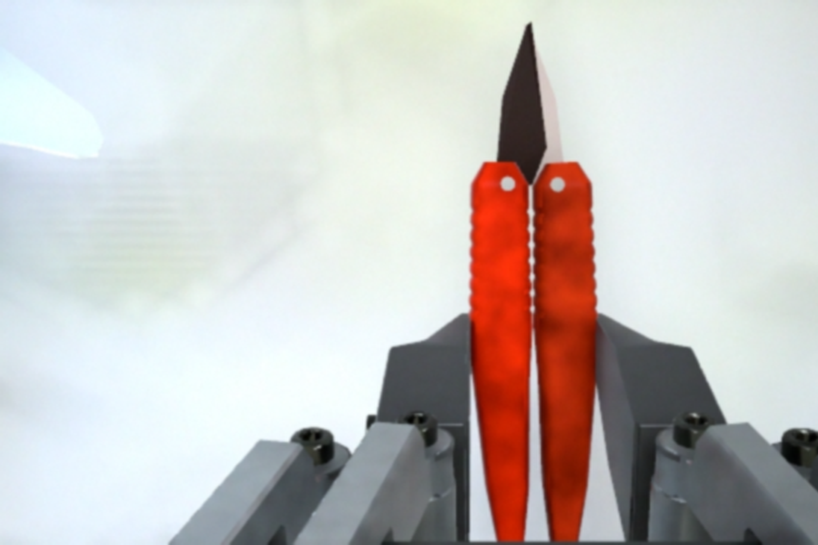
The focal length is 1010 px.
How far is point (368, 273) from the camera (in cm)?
24.6
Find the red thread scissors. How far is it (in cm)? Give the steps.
Pixel: (546, 174)
Endpoints: (469, 281), (596, 281)
Span in pixels = 596 - 469 = 127 px
Real span: about 2.3 cm
Distance = focal length * real span / span in pixels = 1010 * 2.3 / 127 = 18.3 cm
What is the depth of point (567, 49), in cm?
23.5
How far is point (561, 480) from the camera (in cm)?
18.5
